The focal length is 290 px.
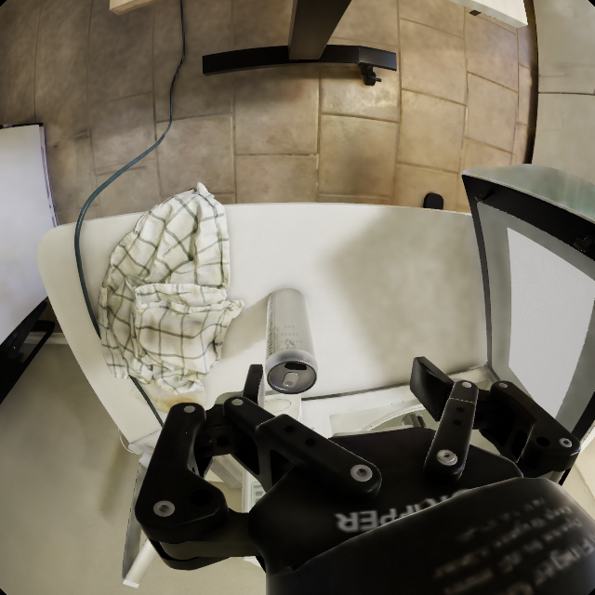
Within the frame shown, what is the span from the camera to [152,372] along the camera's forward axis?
450 mm

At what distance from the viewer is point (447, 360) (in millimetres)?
517

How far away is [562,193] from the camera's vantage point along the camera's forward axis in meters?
0.167

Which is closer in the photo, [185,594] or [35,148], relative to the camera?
[185,594]

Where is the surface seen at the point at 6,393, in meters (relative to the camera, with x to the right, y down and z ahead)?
(-1.433, 0.473, 0.825)

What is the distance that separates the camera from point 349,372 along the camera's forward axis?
1.663ft

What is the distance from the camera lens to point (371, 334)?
464mm

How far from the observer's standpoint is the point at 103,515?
583 millimetres

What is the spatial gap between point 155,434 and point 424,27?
165.0cm

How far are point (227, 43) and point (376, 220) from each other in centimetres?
96.4

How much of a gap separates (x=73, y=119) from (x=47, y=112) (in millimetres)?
181

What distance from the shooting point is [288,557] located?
0.043 meters

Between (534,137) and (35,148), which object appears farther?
(534,137)

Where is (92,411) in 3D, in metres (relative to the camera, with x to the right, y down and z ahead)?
(-0.886, 0.492, 0.950)

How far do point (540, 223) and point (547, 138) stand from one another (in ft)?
3.982

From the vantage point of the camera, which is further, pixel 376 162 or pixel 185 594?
pixel 376 162

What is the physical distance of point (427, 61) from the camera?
78.0 cm
